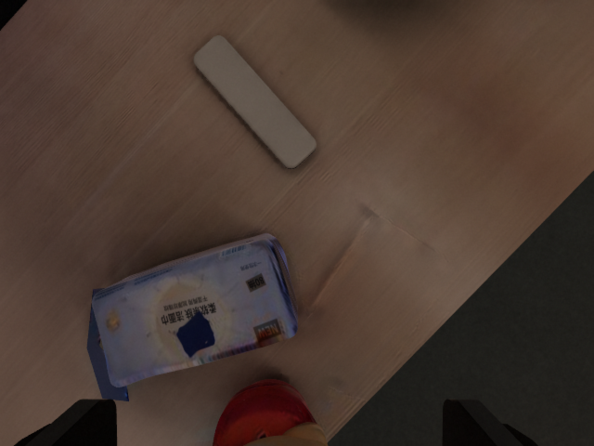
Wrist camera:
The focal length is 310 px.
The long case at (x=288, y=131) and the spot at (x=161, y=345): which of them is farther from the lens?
long case at (x=288, y=131)
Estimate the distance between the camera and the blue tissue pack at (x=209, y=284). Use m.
0.299
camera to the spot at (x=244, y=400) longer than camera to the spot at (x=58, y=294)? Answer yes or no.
no
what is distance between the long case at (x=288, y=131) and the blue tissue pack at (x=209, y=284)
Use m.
0.186
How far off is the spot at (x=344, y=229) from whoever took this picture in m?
0.375
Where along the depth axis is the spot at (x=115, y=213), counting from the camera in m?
0.379
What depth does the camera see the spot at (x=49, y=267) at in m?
0.381
